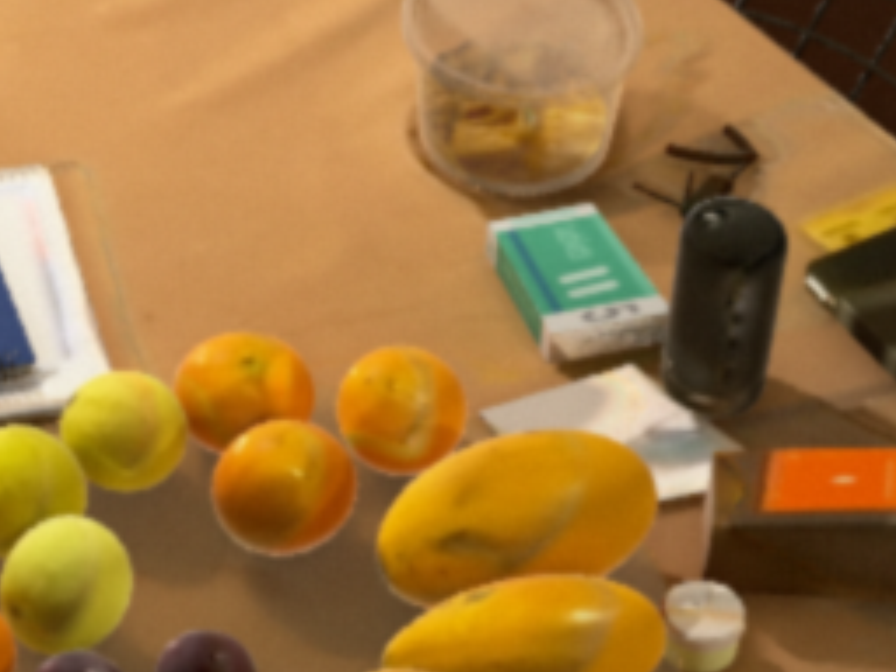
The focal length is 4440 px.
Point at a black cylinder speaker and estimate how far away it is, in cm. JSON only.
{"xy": [701, 316], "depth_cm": 259.8}
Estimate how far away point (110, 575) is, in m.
2.45
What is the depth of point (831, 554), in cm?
252.9
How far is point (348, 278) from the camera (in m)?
2.72
